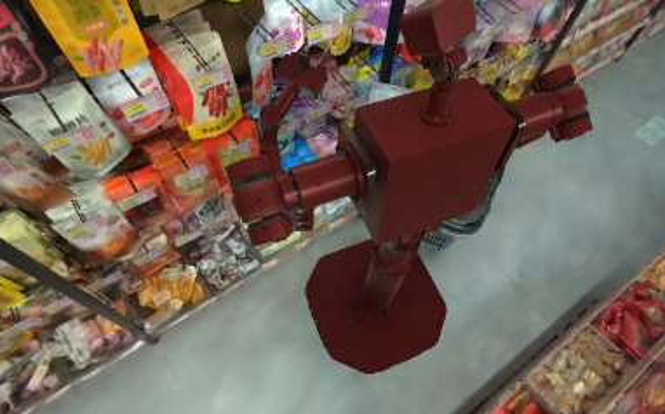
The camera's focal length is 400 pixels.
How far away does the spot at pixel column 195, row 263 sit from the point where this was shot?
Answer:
6.0 feet
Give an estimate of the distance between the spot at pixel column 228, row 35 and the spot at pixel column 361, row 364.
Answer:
4.2 feet
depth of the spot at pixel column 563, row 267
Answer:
6.8 feet
